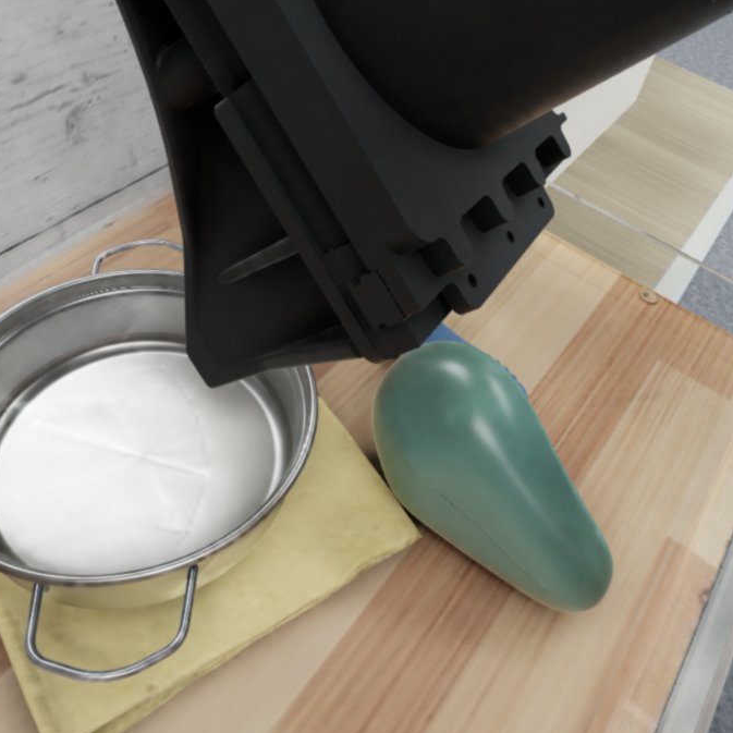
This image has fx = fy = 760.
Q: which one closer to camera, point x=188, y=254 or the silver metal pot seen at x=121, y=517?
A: Point x=188, y=254.
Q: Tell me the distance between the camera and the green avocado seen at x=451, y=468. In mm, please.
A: 209 millimetres.
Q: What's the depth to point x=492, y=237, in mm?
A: 136 millimetres.
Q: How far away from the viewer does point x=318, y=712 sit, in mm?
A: 208 millimetres.
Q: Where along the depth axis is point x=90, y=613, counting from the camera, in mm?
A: 209 millimetres.
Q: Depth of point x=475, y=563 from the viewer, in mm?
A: 237 millimetres.
